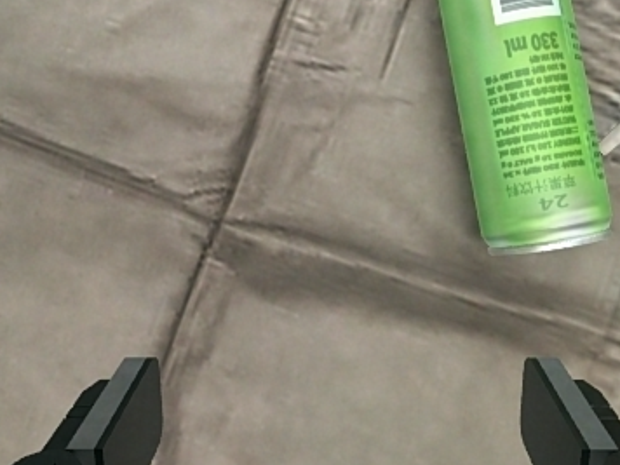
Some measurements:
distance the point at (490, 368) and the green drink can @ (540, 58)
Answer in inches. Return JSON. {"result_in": 5.9}
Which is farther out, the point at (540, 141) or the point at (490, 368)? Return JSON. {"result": "point at (490, 368)"}
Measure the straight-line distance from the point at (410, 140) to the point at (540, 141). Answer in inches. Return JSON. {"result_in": 3.0}
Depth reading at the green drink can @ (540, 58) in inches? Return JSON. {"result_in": 10.5}
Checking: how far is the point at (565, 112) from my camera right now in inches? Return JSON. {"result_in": 10.6}
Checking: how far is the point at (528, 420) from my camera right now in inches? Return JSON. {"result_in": 6.0}
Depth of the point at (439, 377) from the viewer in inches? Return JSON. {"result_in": 13.0}
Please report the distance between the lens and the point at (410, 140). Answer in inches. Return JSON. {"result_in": 12.9}
